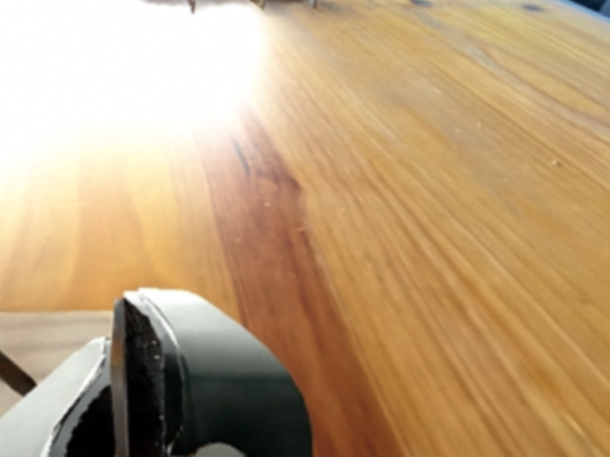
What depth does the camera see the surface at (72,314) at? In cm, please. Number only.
17.4
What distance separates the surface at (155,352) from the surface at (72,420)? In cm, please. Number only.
2.0
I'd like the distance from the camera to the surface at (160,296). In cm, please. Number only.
8.0
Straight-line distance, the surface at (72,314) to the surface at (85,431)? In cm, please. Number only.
10.6
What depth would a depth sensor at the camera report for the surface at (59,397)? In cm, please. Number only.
7.9
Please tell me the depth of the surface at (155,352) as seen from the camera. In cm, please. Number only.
7.4
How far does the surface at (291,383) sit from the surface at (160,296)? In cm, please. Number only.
2.5
